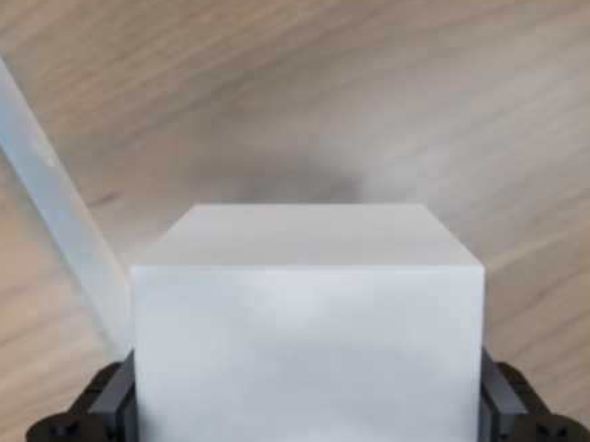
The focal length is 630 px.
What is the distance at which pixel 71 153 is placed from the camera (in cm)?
22.4

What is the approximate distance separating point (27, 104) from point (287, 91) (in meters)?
0.091

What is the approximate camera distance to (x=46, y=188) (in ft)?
0.744

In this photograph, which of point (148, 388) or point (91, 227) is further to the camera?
point (91, 227)

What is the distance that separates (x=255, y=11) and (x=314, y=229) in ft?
0.326

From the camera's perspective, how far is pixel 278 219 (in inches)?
6.26

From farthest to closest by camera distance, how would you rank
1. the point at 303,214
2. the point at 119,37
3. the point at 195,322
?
the point at 119,37, the point at 303,214, the point at 195,322

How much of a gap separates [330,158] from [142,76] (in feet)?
0.234

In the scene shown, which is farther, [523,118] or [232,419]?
[523,118]

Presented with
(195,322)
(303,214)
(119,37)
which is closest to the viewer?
(195,322)

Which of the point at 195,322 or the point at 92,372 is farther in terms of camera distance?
the point at 92,372

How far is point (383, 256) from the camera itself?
0.404 ft

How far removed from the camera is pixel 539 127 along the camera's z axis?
219 mm

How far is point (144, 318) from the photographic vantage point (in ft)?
0.391

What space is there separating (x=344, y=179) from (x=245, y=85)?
4.8cm

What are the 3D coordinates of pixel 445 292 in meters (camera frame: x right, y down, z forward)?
(0.028, 0.013, 0.117)

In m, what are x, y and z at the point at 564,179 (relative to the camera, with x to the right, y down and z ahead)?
(0.095, -0.015, 0.223)

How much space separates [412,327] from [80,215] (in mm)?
150

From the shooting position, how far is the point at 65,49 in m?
0.217

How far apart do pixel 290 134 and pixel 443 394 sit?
0.122 metres

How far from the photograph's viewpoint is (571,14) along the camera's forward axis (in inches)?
8.30

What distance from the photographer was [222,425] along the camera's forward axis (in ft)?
0.404

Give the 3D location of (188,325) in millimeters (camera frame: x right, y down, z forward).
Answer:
(-20, 19, 119)
